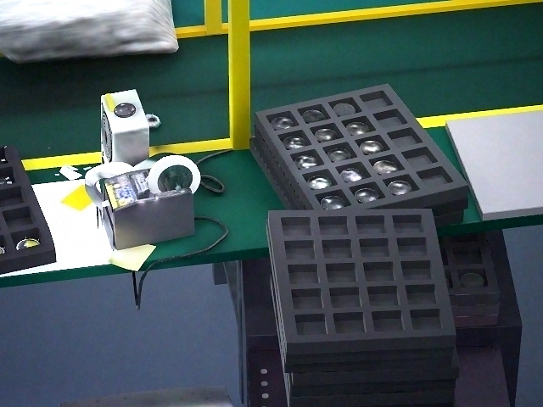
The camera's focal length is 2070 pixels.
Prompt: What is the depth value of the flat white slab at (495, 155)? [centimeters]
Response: Looking through the camera, the flat white slab at (495, 155) is about 468 centimetres away.

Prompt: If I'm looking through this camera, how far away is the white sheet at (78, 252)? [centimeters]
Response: From where the picture was taken, the white sheet at (78, 252) is about 446 centimetres away.

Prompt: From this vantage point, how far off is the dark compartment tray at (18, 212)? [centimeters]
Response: The range from the camera to the dark compartment tray at (18, 212) is 452 centimetres.

